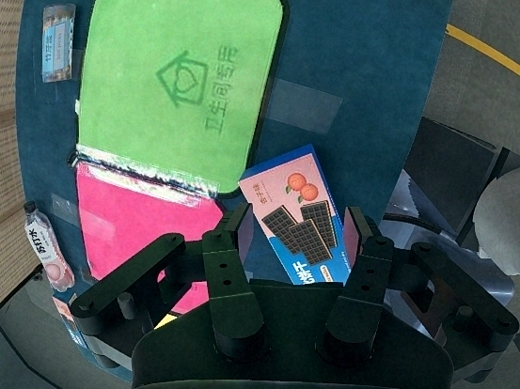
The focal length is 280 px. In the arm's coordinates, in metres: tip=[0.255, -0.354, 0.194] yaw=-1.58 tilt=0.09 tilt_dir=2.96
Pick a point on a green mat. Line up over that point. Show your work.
Green mat: pixel (152, 64)
Going straight down, the gripper lands at: (304, 134)
Offset right in the picture: about -0.204 m
Offset up in the picture: about 0.094 m
Picture right, in the arm's axes = (cos(yaw), sin(yaw)) = (cos(-1.58), sin(-1.58)) = (-0.009, -1.000)
Picture up, in the arm's axes = (-sin(yaw), cos(yaw)) = (1.000, -0.009)
Move = offset right * picture right + offset up * picture up = -0.204 * (-0.009, -1.000) + 0.094 * (1.000, -0.009) = (0.096, 0.203) m
New position = tip + move = (0.255, -0.354) + (0.096, 0.203) = (0.351, -0.151) m
Length of the move = sqrt(0.096^2 + 0.203^2) = 0.225 m
Lined up before the move (within 0.02 m)? 0.225 >= 0.02, so no
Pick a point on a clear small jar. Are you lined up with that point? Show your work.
Clear small jar: pixel (55, 43)
Going straight down, the gripper lands at: (304, 134)
Offset right in the picture: about -0.358 m
Offset up in the picture: about 0.147 m
Picture right, in the arm's axes = (cos(yaw), sin(yaw)) = (cos(-1.58), sin(-1.58)) = (-0.009, -1.000)
Picture up, in the arm's axes = (-sin(yaw), cos(yaw)) = (1.000, -0.009)
Move = offset right * picture right + offset up * picture up = -0.358 * (-0.009, -1.000) + 0.147 * (1.000, -0.009) = (0.150, 0.357) m
New position = tip + move = (0.255, -0.354) + (0.150, 0.357) = (0.405, 0.003) m
Length of the move = sqrt(0.150^2 + 0.357^2) = 0.387 m
Lined up (within 0.02 m)? 0.387 >= 0.02, so no
